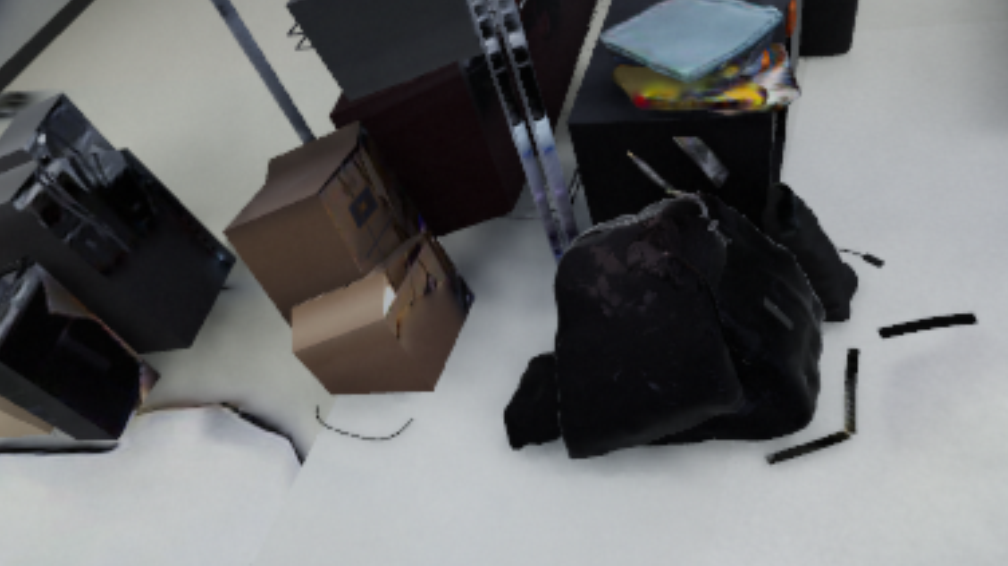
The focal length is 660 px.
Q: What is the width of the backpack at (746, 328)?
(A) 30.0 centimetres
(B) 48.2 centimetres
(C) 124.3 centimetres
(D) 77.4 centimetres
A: B
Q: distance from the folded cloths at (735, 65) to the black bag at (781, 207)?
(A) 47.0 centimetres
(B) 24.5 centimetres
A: B
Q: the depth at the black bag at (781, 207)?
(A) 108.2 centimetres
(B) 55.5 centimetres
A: A
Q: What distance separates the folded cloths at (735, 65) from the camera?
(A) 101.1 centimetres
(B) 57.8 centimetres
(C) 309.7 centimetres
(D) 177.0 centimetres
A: A
